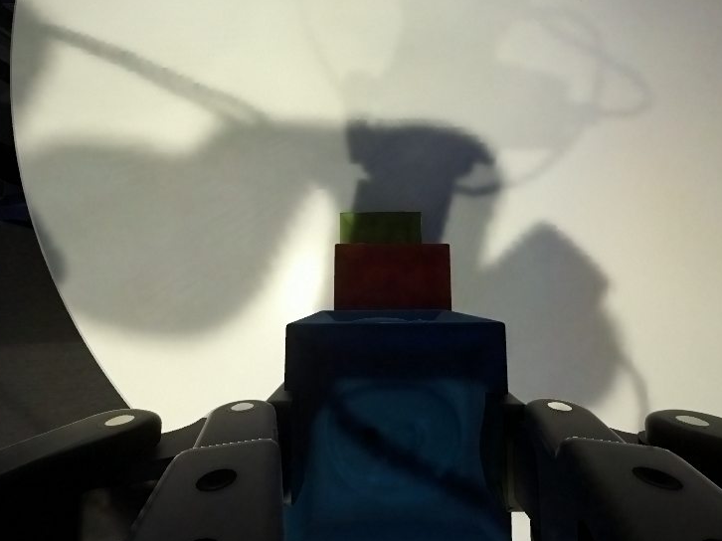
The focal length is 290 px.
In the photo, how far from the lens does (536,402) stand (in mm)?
58

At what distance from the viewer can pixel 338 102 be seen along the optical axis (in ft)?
0.833

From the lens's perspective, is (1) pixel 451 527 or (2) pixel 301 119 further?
(2) pixel 301 119

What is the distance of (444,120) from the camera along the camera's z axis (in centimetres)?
24.9

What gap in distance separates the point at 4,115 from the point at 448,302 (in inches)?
67.79

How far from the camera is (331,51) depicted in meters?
0.257

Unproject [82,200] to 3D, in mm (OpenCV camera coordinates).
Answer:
(-239, -61, 258)

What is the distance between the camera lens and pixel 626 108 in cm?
24.3

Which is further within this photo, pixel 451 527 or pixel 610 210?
pixel 610 210

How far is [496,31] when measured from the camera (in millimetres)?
252

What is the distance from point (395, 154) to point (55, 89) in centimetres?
30.8

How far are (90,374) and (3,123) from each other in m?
0.957

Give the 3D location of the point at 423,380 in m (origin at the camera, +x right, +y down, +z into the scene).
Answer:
(0.016, 0.027, 0.074)

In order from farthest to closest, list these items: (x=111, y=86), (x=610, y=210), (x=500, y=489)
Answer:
(x=111, y=86)
(x=610, y=210)
(x=500, y=489)

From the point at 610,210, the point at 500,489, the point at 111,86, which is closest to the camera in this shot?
the point at 500,489

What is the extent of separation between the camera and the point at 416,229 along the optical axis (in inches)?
7.56

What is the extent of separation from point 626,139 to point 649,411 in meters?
0.222

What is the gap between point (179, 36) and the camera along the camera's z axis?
0.263m

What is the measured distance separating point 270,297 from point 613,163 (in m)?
0.309

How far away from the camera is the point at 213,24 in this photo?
0.263 metres

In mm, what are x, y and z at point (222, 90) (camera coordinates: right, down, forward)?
(-121, -159, 259)

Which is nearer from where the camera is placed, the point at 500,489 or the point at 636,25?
the point at 500,489

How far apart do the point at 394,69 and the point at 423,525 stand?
0.984 ft
